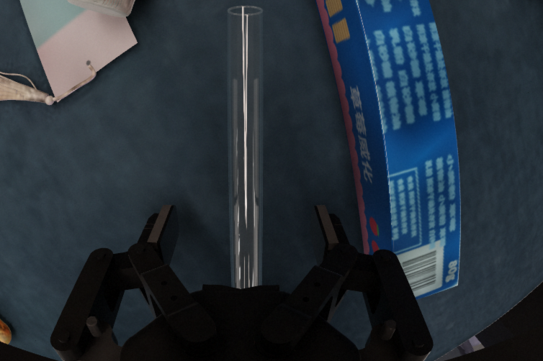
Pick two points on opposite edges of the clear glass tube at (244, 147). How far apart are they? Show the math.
True span ≈ 1.9 cm
Edge pixels: (228, 147), (262, 147)
Span in the image = 262 − 228 = 34 px
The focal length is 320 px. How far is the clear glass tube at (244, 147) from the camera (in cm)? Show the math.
Distance from the camera = focal length × true span ÷ span in the image = 320 × 1.9 ÷ 34 = 17.9 cm
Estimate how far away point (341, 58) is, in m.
0.167
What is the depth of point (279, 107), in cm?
19.1
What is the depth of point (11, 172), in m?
0.198
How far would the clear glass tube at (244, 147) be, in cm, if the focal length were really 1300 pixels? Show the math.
Distance from the camera = focal length × true span ÷ span in the image = 1300 × 1.9 ÷ 34 = 72.6 cm
